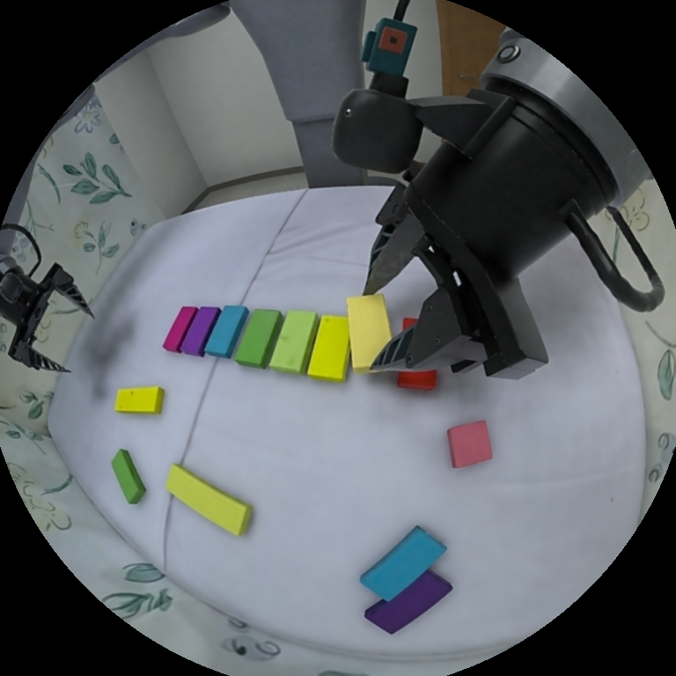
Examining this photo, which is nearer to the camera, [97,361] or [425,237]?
[425,237]

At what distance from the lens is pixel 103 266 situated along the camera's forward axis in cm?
39.4

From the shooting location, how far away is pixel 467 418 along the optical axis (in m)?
0.171

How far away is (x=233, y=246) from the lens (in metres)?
0.338

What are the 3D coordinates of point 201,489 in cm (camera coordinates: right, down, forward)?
(-11.7, 13.0, 15.8)

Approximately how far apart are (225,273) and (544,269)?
1.419 feet

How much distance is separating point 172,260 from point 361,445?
43.6cm

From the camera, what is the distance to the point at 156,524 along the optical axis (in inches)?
5.81

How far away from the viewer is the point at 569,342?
0.180 m

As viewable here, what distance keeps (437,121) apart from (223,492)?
10.20 inches

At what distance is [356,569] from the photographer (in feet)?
0.407

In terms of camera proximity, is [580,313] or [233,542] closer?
[233,542]

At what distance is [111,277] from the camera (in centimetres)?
41.6

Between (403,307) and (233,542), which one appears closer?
(233,542)

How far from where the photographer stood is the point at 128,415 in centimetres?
21.6

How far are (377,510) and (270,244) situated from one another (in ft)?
1.096

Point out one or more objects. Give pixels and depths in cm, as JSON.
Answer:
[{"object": "blue block", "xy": [415, 546], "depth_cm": 12.0}, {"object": "dark purple block", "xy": [435, 590], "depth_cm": 9.7}, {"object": "pale yellow block", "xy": [371, 326], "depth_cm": 17.4}, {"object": "light green block", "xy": [295, 356], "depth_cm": 20.9}, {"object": "long yellow-green block", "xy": [222, 509], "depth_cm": 14.9}]

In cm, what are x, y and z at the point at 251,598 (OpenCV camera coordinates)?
(-7.3, 22.0, 11.2)
